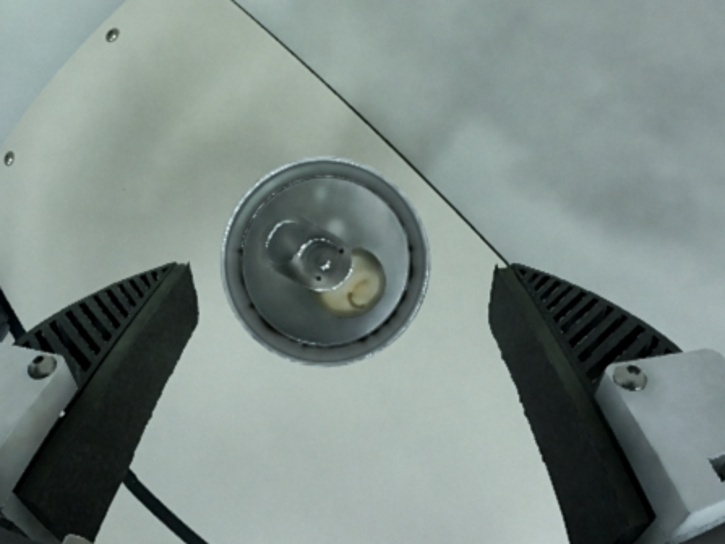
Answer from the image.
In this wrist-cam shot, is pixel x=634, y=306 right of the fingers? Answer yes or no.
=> Yes.
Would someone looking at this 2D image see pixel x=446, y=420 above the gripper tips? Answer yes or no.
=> No.
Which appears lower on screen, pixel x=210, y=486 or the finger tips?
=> Pixel x=210, y=486.
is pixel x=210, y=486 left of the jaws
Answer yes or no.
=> Yes.
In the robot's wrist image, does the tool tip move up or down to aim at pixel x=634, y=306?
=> down
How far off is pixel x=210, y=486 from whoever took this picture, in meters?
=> 0.240
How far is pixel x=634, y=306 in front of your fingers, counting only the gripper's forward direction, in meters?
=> 0.014
